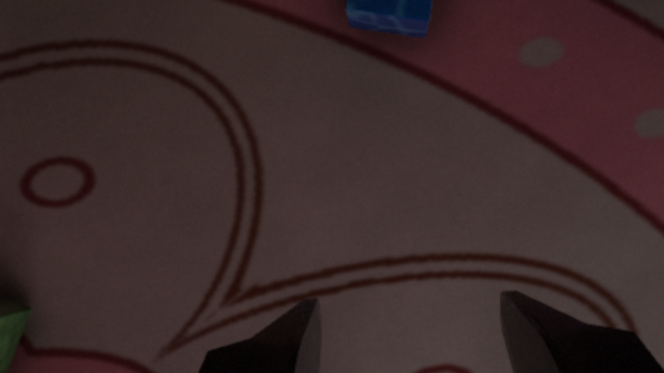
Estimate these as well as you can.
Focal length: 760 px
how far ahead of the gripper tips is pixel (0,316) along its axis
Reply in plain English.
44 mm in the pointing direction.

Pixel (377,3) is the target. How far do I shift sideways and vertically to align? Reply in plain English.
Slide 5 mm to the left and 52 mm up.

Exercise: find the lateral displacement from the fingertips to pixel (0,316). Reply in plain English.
About 98 mm to the left.

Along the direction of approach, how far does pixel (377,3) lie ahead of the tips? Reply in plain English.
About 58 mm, forward only.

